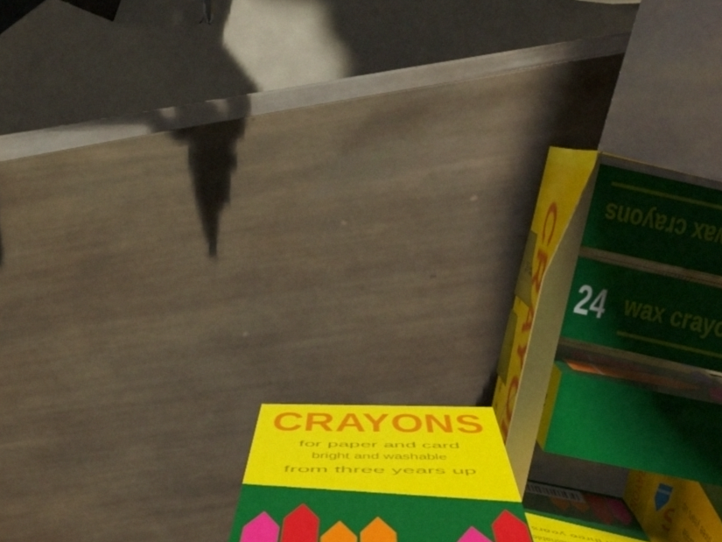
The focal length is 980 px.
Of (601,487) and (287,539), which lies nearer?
(287,539)

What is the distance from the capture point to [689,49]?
297 millimetres

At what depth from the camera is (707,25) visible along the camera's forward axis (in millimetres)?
293

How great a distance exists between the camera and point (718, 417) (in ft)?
1.098

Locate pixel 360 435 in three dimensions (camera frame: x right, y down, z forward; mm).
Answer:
(0, 45, 269)

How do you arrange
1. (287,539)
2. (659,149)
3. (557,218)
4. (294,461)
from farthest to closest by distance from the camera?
1. (557,218)
2. (659,149)
3. (294,461)
4. (287,539)

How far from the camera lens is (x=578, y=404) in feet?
1.095

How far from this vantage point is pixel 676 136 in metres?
0.312

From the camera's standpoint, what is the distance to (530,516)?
390mm

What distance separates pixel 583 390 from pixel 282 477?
0.428 ft

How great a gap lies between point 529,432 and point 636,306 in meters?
0.055

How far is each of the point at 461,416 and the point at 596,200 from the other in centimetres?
9.0

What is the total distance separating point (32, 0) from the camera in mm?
462

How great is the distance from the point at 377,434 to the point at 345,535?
0.172 feet

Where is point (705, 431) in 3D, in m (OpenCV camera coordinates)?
(0.118, 0.055, 0.335)

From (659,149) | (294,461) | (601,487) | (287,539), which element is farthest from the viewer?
(601,487)

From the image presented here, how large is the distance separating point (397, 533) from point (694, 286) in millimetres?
155

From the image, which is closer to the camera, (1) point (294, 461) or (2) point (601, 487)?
(1) point (294, 461)

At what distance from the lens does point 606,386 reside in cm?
33.3

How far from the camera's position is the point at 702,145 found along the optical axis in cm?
31.3

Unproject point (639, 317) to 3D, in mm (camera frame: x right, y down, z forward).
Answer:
(93, 15, 328)

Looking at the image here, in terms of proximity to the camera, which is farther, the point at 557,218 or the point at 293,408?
the point at 557,218

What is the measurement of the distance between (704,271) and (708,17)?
0.083 meters
